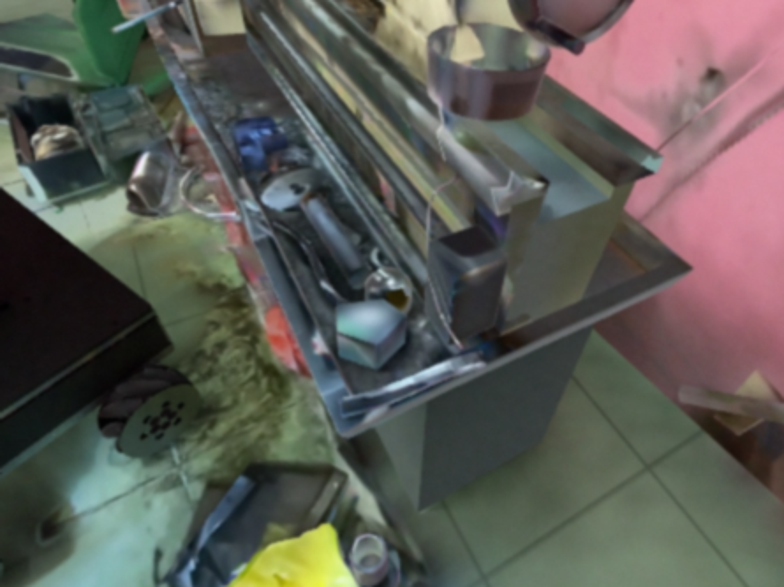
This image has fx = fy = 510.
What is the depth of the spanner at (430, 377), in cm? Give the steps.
Actual span ≈ 14.5 cm
Endpoints: (340, 410), (484, 358)
Span in the image = sqrt((484 - 340)^2 + (410 - 358)^2) = 153 px
Depth = focal length * actual span / span in the image = 510 * 14.5 / 153 = 48.3 cm
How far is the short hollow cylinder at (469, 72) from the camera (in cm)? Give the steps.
Actual span ≈ 9.5 cm
Endpoints: (426, 72), (544, 72)
Span in the image = 544 - 426 = 118 px
Depth = focal length * actual span / span in the image = 510 * 9.5 / 118 = 41.1 cm
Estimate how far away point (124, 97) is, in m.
1.659
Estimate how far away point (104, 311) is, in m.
0.886
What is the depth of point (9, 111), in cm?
150.8
